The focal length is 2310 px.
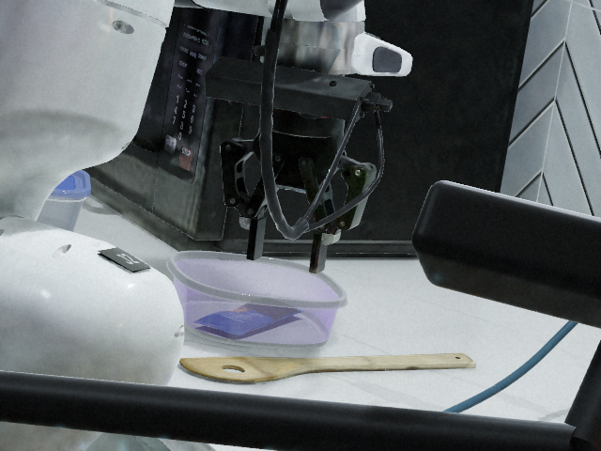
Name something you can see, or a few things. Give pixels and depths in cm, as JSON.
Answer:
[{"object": "wooden spatula", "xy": [269, 365], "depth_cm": 205.6}, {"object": "purple container", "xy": [236, 299], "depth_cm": 209.1}]

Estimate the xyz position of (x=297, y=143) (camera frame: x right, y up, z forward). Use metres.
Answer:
(-0.003, 0.072, 2.021)

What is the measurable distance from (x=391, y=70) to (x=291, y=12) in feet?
0.504

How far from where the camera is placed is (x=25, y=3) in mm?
1402

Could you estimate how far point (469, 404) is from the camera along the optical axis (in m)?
1.886

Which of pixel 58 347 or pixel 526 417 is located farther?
pixel 526 417

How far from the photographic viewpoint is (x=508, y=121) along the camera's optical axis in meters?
2.531

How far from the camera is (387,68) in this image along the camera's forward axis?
201.5 cm

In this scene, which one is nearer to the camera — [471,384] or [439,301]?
[471,384]

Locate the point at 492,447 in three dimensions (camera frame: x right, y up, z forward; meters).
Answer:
(0.066, -0.077, 0.797)

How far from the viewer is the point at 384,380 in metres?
2.079

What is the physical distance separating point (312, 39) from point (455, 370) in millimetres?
364

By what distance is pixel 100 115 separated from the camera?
140.5 centimetres

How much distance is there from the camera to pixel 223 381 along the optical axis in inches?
79.00

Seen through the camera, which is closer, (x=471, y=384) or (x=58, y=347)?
(x=58, y=347)

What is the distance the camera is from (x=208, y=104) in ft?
7.724

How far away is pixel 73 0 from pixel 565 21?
1.216 metres

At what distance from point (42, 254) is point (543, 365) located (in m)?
0.904
